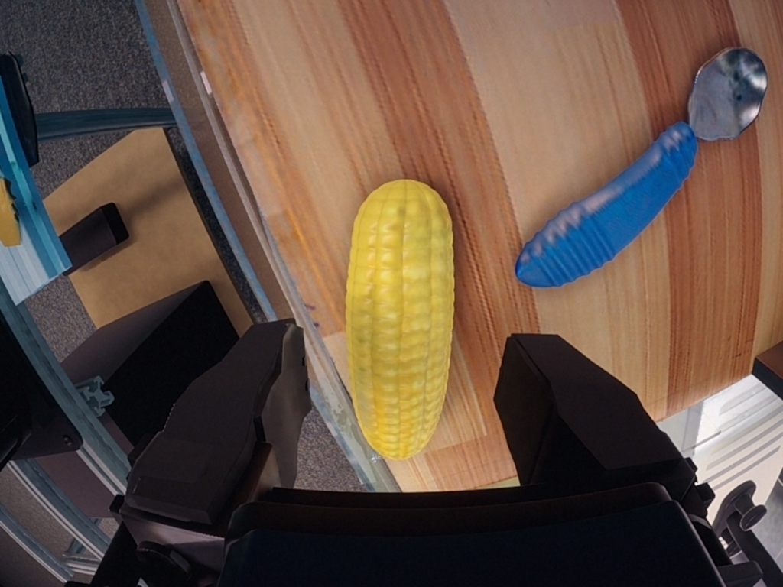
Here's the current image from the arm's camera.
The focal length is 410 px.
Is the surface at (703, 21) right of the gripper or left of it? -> Right.
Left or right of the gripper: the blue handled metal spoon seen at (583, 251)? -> Right.
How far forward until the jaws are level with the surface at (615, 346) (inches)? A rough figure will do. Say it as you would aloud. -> Two inches.
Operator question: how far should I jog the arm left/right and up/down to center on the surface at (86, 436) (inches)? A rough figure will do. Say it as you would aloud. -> Left seven inches, then down four inches.
